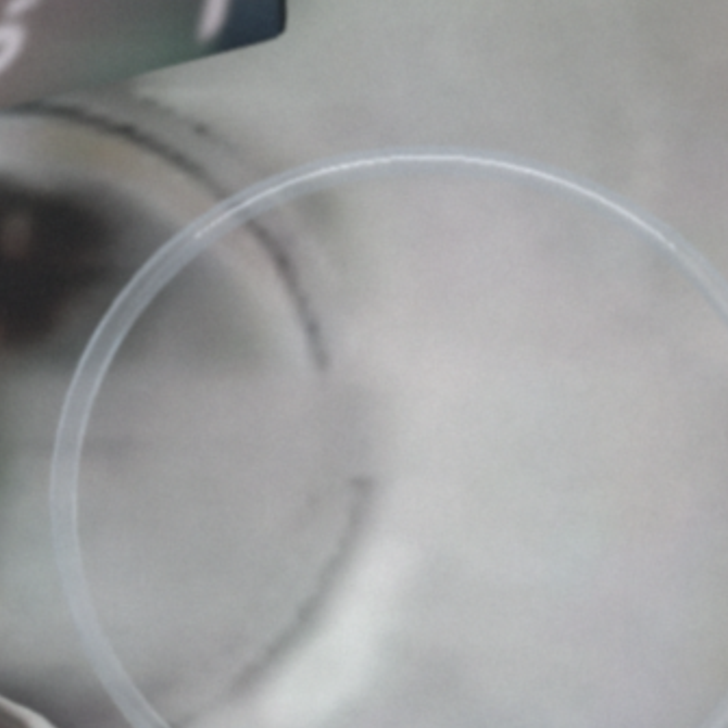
Straight-line distance, the point at (x=522, y=294) to the point at (x=266, y=250)? Measure in centimetres. A rough figure will do.
~3 centimetres
Could you work out the distance between the point at (x=166, y=148) and the point at (x=505, y=235)? Measure in centimetres. A rough figure will do.
~4 centimetres
The point at (x=505, y=235) is how far from the camera? Measure in centimetres. A rough figure will do.
~72 centimetres
For the log: distance between the point at (x=666, y=498) and the point at (x=526, y=370)? Measure in centimetres. A rough figure will do.
~2 centimetres
